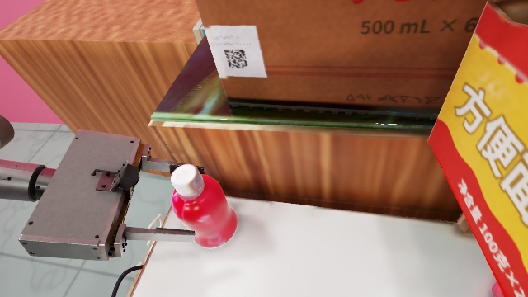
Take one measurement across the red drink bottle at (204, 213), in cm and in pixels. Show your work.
True span ~ 6.4 cm
Opposite edges: (184, 225), (226, 201)
Span in pixels = sqrt((226 - 184)**2 + (225 - 201)**2) = 48 px
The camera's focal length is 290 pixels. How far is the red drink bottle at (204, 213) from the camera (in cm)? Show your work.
Depth = focal length * true span / span in pixels = 290 * 6.4 / 48 = 38.7 cm
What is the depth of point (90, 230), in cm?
32.6
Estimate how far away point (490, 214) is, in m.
0.227
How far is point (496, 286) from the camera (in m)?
0.341
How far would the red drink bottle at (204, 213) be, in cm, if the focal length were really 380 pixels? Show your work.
Depth = focal length * true span / span in pixels = 380 * 6.4 / 48 = 50.7 cm
